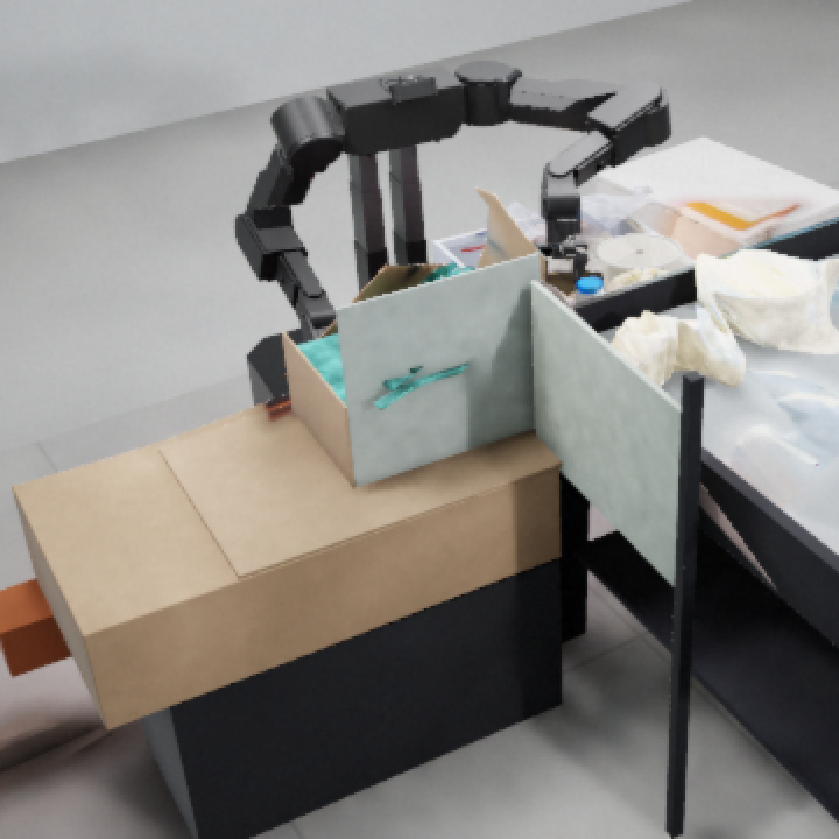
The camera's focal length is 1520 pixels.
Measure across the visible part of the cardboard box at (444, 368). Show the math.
Physical size: about 39.3 cm
Opposite edges: (375, 276), (497, 440)
Apparent size = sqrt((497 - 375)^2 + (440 - 276)^2) = 204 px
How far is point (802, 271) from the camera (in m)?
2.891
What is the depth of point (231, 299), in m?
4.419
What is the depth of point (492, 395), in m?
2.744
